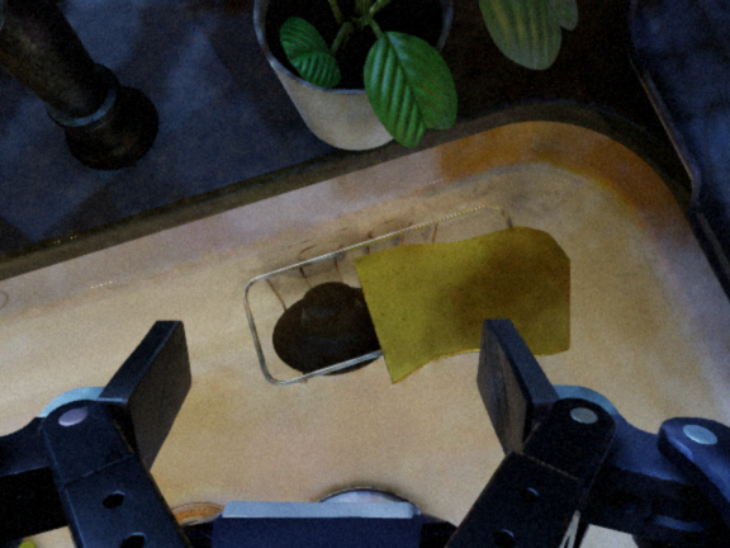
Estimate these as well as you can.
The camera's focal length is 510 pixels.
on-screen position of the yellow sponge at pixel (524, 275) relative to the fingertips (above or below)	above
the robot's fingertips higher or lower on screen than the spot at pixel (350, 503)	higher
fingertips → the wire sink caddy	0.18m
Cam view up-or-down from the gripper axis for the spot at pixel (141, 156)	up
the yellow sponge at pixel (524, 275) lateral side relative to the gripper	right
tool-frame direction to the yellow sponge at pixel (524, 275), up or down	down
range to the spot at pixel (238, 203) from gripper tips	0.14m
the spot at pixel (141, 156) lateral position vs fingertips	left: 0.10m
